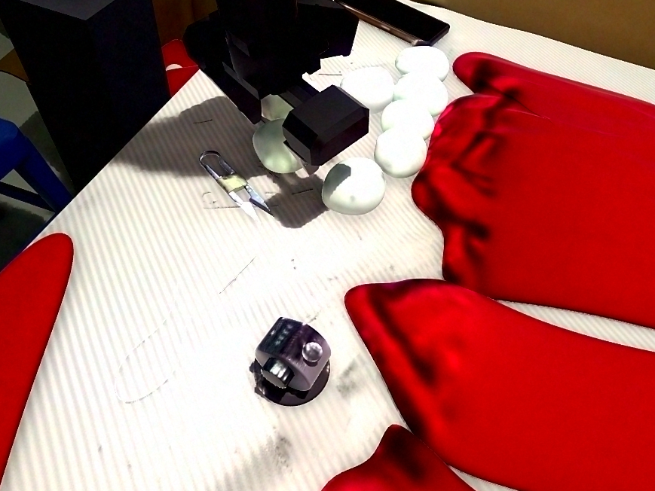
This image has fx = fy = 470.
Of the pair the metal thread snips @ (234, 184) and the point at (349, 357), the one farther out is the metal thread snips @ (234, 184).
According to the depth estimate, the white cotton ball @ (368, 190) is 41.9 cm from the camera.
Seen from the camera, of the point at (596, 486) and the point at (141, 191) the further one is the point at (141, 191).
